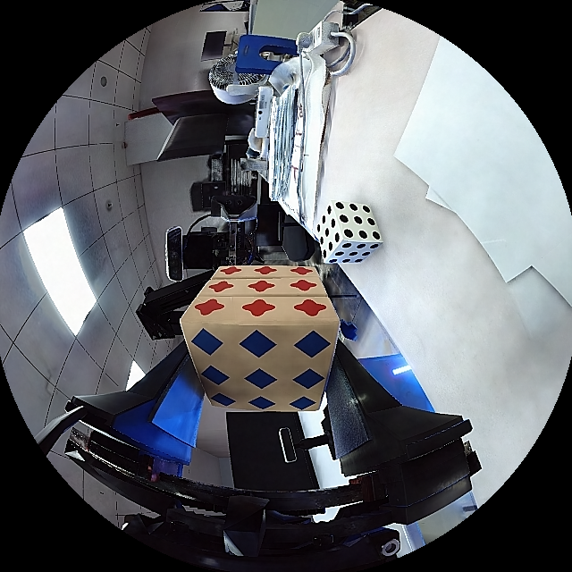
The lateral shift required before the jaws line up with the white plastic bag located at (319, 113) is 8 centimetres right.
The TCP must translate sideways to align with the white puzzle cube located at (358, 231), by 9 centimetres right.
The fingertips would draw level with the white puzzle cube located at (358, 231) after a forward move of 13 centimetres.
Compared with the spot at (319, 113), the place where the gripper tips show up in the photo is lower.
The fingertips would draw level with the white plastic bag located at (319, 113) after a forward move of 34 centimetres.
